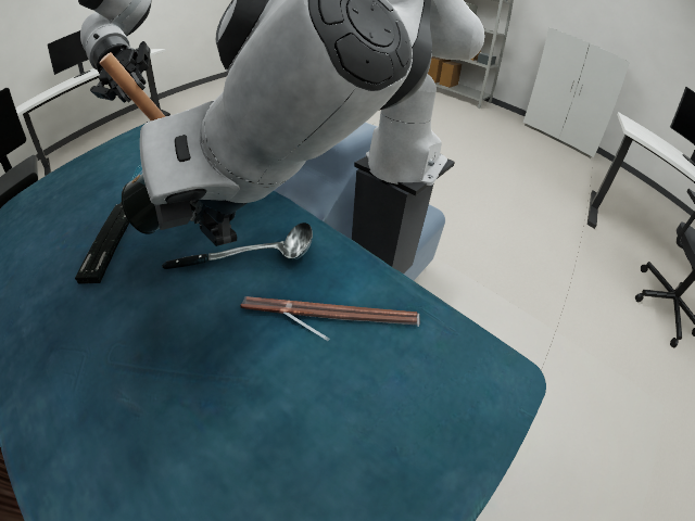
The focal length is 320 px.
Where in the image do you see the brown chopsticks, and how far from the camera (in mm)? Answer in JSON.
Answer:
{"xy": [361, 316], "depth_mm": 436}

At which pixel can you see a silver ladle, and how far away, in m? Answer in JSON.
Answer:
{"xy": [290, 250], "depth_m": 0.525}

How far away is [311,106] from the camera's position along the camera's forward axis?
0.142 m

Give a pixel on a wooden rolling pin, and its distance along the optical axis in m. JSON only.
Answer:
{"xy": [111, 65], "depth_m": 0.322}

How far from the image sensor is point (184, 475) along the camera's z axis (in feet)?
0.900

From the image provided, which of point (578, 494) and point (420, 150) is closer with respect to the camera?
point (420, 150)

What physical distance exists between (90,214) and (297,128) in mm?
731

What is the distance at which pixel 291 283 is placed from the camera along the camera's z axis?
18.96 inches

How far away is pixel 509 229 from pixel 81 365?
1.912 m

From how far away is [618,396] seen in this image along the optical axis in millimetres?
952

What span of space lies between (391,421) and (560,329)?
4.162 feet

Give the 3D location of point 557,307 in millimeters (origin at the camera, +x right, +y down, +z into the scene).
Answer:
(1009, 227, 1292)

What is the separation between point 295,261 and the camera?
1.688ft

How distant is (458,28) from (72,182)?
106.9 cm

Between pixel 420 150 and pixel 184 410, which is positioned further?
pixel 420 150

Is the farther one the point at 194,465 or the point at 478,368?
the point at 478,368

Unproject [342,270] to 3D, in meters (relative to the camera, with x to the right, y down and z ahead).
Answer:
(-0.008, 0.016, 0.505)

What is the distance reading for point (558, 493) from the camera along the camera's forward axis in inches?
28.51

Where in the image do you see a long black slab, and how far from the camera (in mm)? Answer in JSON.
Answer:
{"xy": [91, 271], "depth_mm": 451}

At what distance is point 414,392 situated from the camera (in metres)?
0.370

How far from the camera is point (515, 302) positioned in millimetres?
1311
